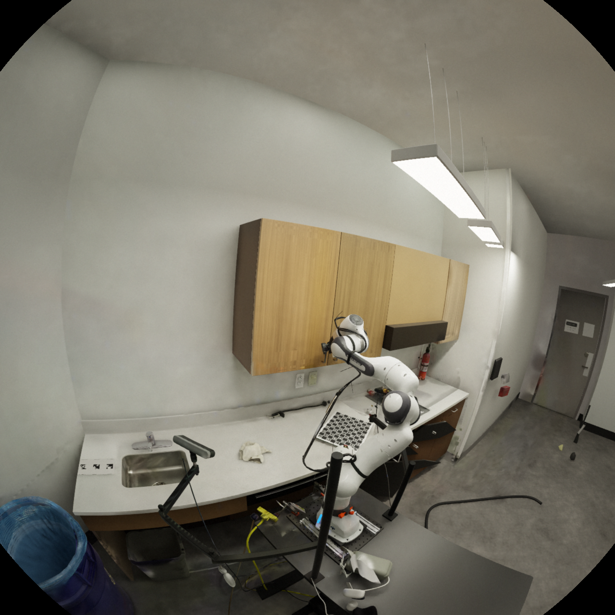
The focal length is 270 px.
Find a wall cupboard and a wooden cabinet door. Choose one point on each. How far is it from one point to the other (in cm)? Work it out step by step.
Wall cupboard: pixel (244, 351), depth ≈ 136.4 cm
Wooden cabinet door: pixel (303, 259), depth ≈ 130.7 cm
Offset in the image plane ≈ 56.4 cm
Depth offset = 136.4 - 130.7 = 5.7 cm
Straight-line distance = √(offset in the image plane² + depth offset²) = √(56.4² + 5.7²) = 56.7 cm
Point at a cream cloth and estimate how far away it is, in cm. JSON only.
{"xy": [255, 456], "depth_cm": 129.0}
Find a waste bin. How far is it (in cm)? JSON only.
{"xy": [152, 557], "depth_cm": 99.2}
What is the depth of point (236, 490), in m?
1.043
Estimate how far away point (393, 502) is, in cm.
96.3
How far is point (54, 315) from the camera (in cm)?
93.4
